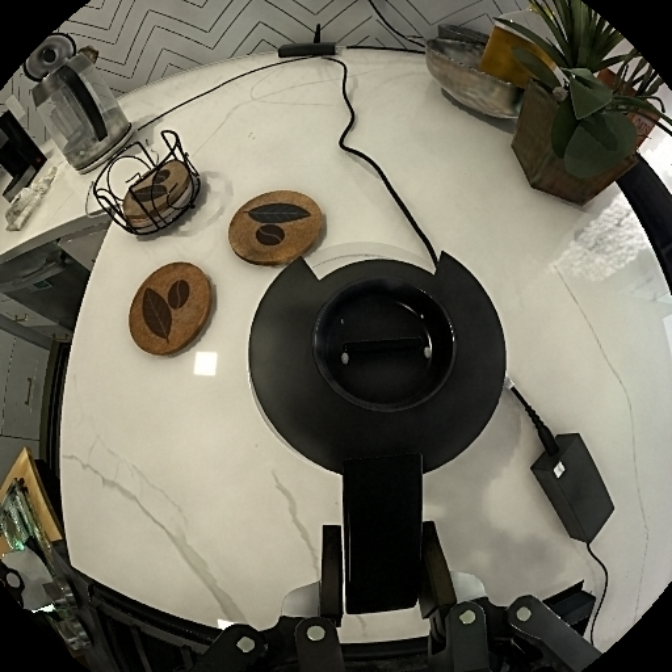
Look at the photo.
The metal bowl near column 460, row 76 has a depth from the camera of 292 mm.
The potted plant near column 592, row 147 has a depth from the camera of 160 mm.
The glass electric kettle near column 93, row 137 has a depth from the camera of 302 mm.
